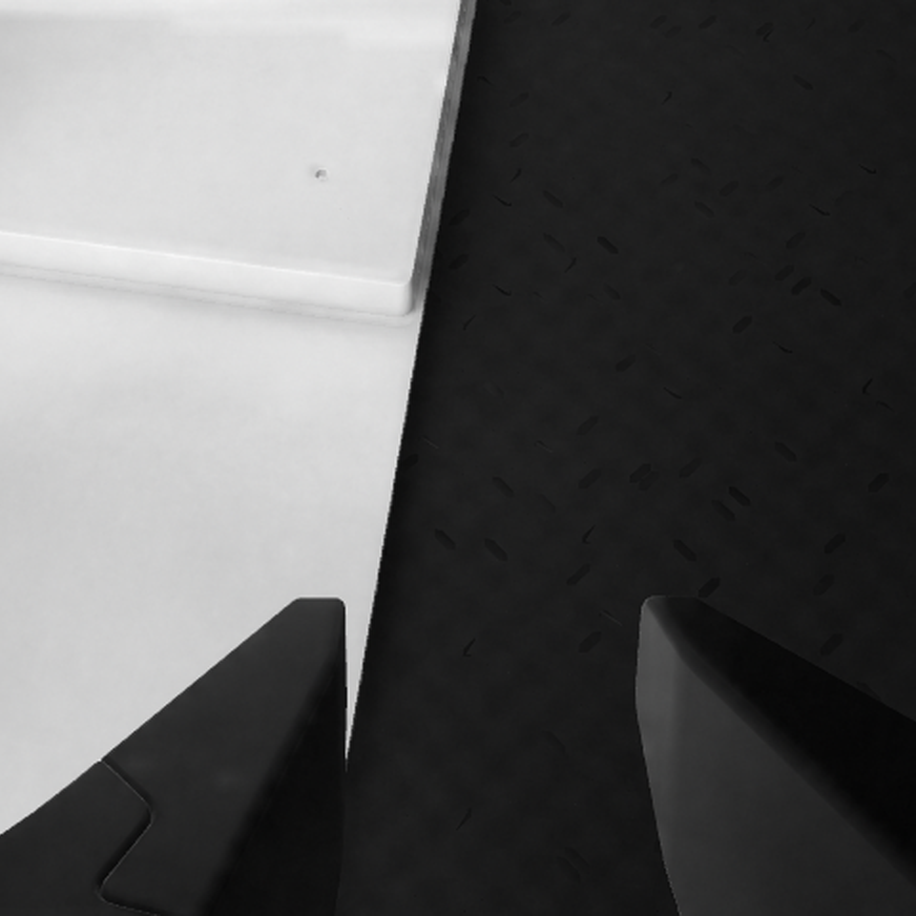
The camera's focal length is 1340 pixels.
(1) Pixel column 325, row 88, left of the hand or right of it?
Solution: Left
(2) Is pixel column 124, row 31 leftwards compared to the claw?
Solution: Yes
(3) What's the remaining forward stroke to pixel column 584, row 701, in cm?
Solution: Approximately 12.1 centimetres
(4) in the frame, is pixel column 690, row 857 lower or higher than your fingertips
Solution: Lower
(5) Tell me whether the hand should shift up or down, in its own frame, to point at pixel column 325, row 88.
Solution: Up
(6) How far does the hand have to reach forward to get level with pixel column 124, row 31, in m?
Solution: Approximately 0.214 metres
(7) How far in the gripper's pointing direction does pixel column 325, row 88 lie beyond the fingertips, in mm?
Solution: Approximately 202 millimetres
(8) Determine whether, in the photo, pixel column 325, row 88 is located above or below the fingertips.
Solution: Above
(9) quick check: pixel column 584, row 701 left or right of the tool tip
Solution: Right
